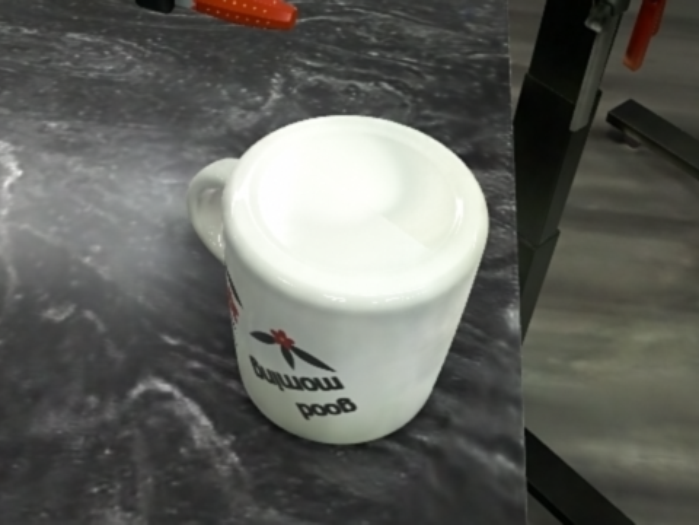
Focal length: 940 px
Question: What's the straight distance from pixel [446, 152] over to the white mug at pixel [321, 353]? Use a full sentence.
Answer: Between pixel [446, 152] and the white mug at pixel [321, 353], the distance is 94 mm.

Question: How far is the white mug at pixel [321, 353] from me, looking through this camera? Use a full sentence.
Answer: Relative to the camera, the white mug at pixel [321, 353] sits at a depth of 341 mm.

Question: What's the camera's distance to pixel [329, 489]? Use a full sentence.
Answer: From the lens, pixel [329, 489] is about 384 mm away.

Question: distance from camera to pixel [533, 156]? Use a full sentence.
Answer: The z-distance from the camera to pixel [533, 156] is 1088 mm.

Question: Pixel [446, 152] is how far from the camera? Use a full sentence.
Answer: The camera's distance to pixel [446, 152] comes out to 368 mm.

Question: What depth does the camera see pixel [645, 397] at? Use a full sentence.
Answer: The range from the camera to pixel [645, 397] is 1617 mm.

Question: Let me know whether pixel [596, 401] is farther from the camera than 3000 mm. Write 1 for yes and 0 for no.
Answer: 0

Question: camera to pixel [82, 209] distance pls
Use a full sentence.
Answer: Along the camera's viewing axis, pixel [82, 209] is 475 mm out.

